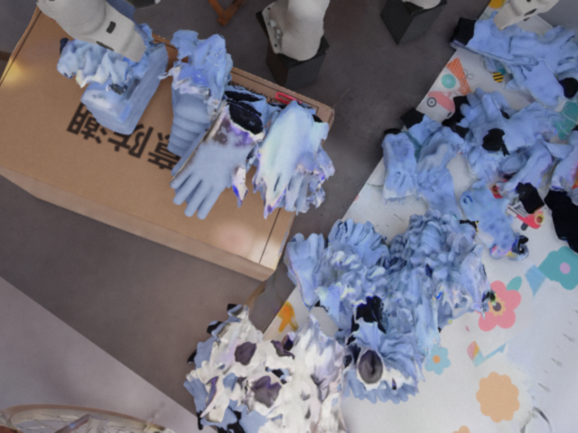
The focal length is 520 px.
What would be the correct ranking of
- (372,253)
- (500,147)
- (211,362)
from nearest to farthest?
(211,362) < (372,253) < (500,147)

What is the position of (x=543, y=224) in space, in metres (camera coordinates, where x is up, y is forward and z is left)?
(-0.029, 1.899, -0.954)

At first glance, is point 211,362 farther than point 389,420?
No

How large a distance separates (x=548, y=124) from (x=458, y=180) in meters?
0.387

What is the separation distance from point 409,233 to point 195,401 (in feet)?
2.782

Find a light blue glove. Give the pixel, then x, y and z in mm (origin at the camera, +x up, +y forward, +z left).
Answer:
(91, 65), at (305, 1061, 397)

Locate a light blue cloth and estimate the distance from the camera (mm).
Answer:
(470, 200), 1823 mm

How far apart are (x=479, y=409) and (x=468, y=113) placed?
1054mm

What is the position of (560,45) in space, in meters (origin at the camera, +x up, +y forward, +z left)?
(0.654, 1.931, -1.037)

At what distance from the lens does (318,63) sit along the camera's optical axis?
5.817ft

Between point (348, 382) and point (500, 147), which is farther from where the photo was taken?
point (500, 147)

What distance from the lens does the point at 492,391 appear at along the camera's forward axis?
5.757 ft

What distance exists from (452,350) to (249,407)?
0.761 metres

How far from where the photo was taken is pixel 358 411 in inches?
66.64

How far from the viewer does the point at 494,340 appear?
1.791 m

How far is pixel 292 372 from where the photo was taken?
1.496 meters

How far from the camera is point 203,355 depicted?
1589 mm

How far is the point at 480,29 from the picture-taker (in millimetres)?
1870

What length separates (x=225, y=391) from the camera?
1461mm
